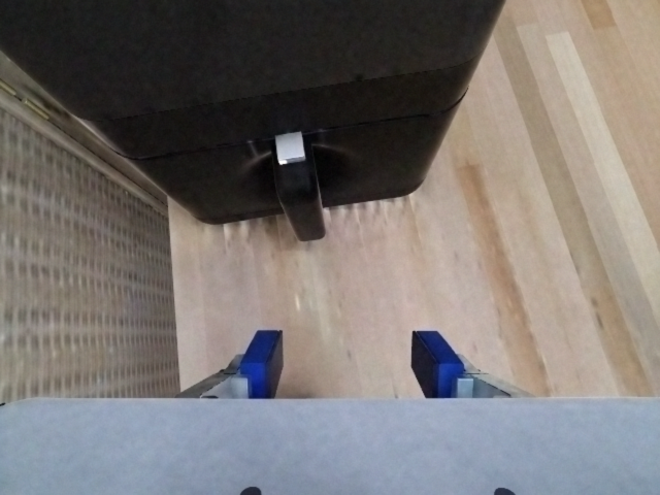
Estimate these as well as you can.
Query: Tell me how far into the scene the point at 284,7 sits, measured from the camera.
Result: Roughly 6.5 inches from the viewpoint.
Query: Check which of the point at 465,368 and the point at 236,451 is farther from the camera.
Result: The point at 465,368 is farther.
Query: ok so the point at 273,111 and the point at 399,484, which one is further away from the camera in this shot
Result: The point at 273,111 is the farther one.
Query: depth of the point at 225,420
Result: It's roughly 3.2 inches from the lens.
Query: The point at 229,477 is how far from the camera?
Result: Roughly 2.5 inches from the viewpoint.
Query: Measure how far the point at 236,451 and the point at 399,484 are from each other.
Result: The distance is about 1.3 inches.
